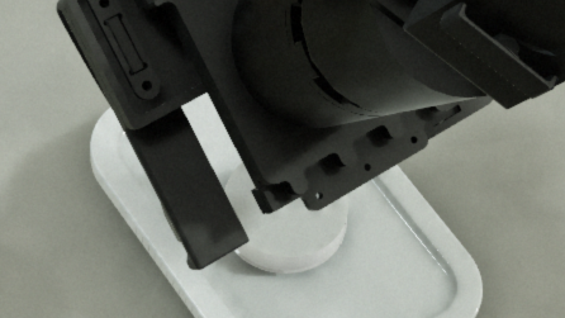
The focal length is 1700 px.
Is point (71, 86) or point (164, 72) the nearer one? point (164, 72)
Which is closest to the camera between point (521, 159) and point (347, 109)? point (347, 109)
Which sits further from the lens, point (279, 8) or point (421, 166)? point (421, 166)
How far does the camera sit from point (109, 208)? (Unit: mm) 714 mm
